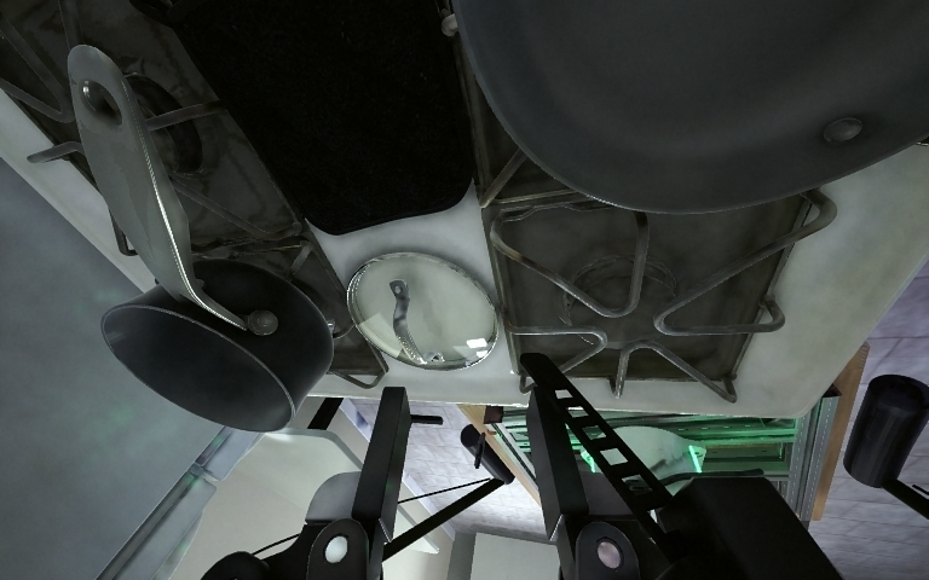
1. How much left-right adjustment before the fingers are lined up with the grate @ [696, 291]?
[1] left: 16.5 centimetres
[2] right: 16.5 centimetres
2
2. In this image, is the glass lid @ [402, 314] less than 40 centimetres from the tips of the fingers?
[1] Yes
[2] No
1
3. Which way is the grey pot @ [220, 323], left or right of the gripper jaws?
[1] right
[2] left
2
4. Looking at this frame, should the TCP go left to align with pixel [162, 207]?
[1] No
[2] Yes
2
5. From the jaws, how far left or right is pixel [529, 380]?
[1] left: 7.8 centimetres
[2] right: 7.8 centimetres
2
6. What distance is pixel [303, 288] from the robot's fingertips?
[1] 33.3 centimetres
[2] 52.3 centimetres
1
